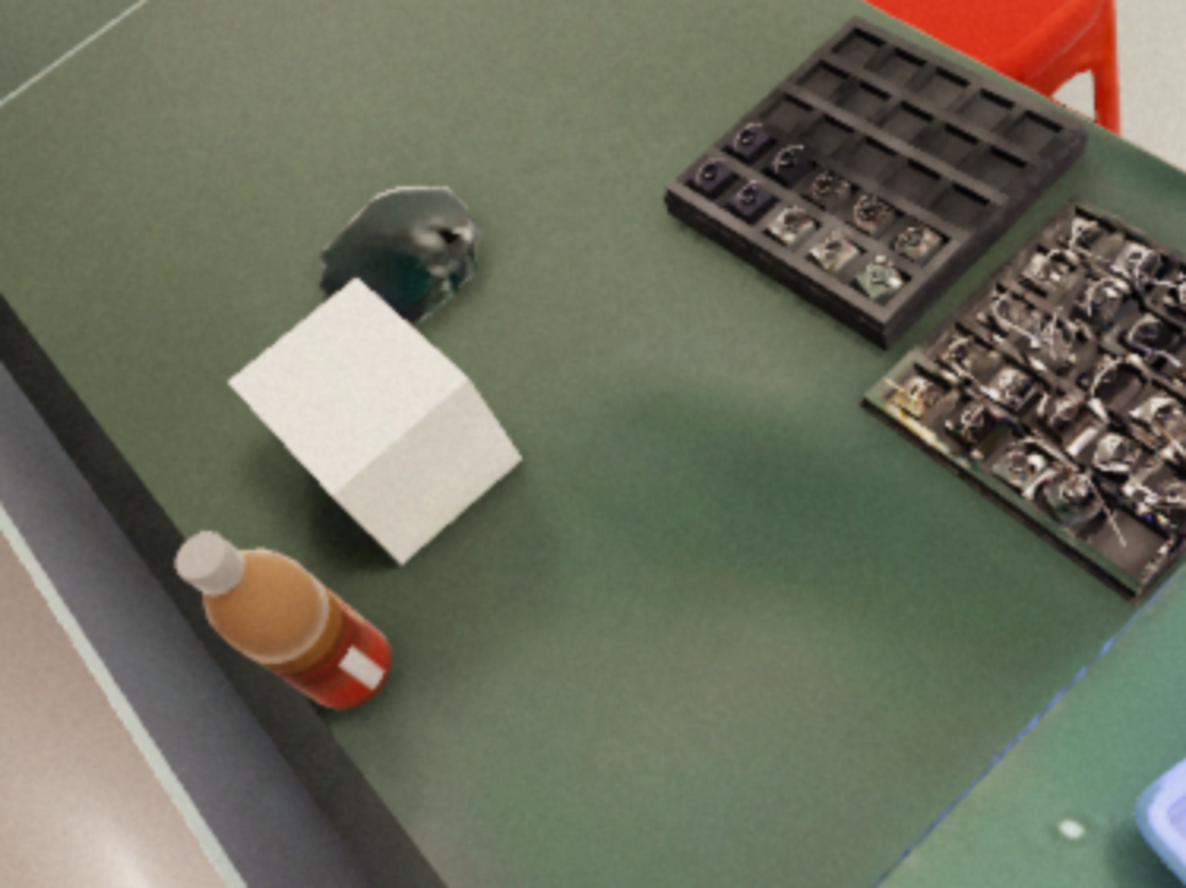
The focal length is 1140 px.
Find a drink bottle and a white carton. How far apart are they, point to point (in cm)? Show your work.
Drink bottle: pixel (298, 646), depth ≈ 72.8 cm
White carton: pixel (368, 418), depth ≈ 79.8 cm
Offset across the image ≈ 15.4 cm
Depth offset = 79.8 - 72.8 = 7.0 cm
Straight-line distance = sqrt(offset across the image^2 + depth offset^2) = sqrt(15.4^2 + 7.0^2) = 16.9 cm
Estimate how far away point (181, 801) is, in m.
1.176
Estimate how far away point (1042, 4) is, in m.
1.376
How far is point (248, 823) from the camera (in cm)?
130.5
